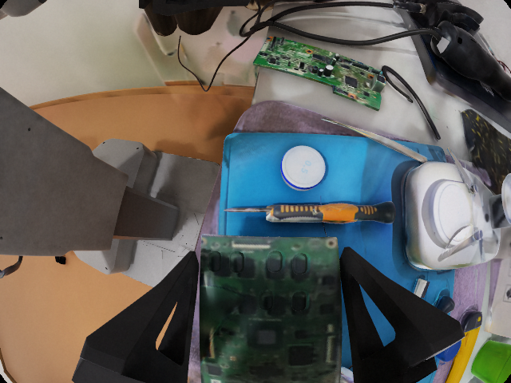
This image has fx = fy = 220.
(1) How much further along its pointing direction must the tool tip go to reach the level of the black cord near column 304, row 7? Measure in cm.
Solution: 22.0cm
(2) Would the hand remain short of the black heat gun near column 461, row 61 following a 26cm forward move along its axis? Yes or no?
Solution: No
(3) My fingers vs the green circuit board near column 347, row 85: how far apart, left to right? Measure in cm.
Solution: 8.7cm to the right
(4) Find the distance between the green circuit board near column 347, row 85 and the camera. Measure in cm.
Solution: 19.0cm
(5) How far must the jaws travel forward to reach the level of the purple cloth near column 309, row 120? Measure in cm.
Solution: 11.0cm
